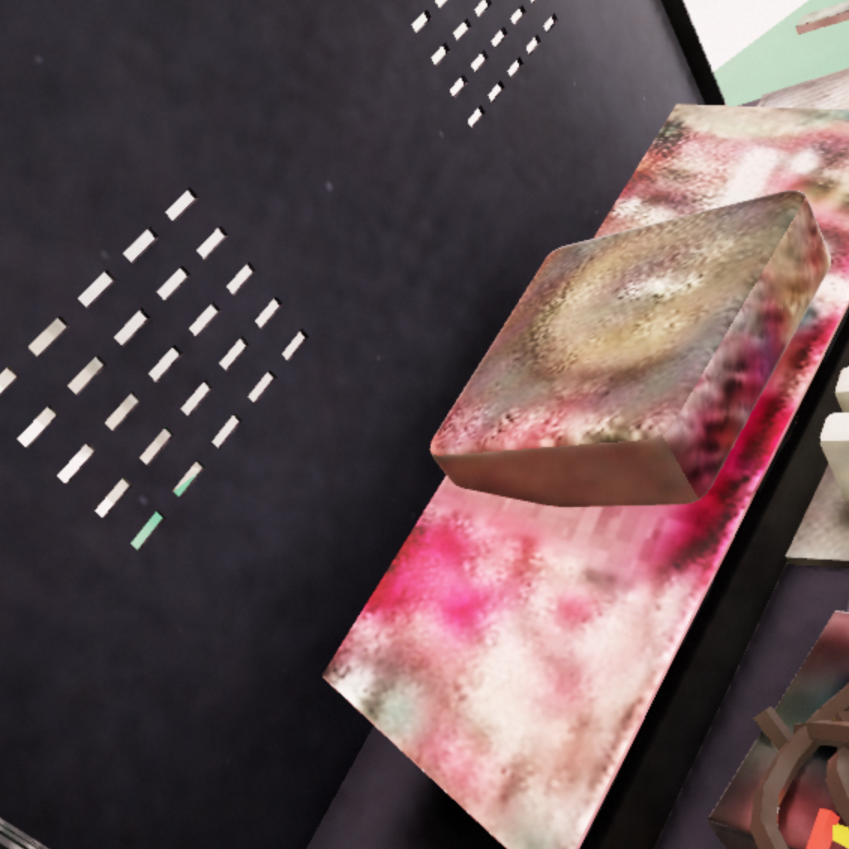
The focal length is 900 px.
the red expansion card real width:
6.0cm.
